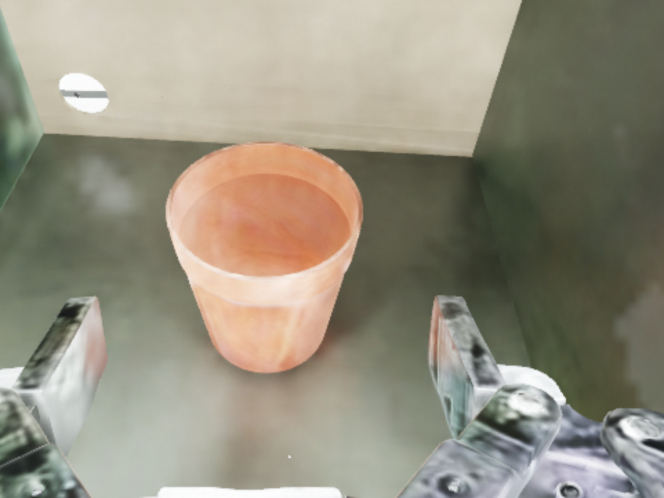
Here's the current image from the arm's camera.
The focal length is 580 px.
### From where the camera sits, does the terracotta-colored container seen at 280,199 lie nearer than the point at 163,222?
Yes.

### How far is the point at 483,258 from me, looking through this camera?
It's roughly 12.7 inches from the lens.

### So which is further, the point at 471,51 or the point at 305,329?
The point at 471,51, I'd say.

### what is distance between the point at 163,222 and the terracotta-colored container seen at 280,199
About 3.7 inches apart.

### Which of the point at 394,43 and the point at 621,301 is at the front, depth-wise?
I'd say the point at 621,301.

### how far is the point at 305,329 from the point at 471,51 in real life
Estimated: 7.3 inches.

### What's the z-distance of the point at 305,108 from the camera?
The camera is 13.8 inches from the point at 305,108.

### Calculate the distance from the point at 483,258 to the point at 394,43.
roughly 5.0 inches

